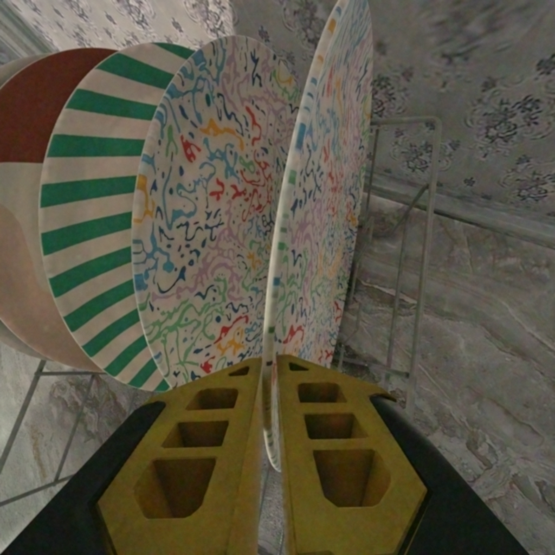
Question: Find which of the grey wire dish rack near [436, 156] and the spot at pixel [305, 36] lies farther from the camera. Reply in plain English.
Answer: Probably the spot at pixel [305, 36].

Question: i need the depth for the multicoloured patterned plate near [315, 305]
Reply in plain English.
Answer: Looks like 17.6 cm.

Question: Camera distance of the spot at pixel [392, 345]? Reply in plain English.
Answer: It's roughly 23.2 cm from the lens.

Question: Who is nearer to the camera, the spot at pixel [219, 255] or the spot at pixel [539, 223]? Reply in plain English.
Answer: Closer: the spot at pixel [219, 255]

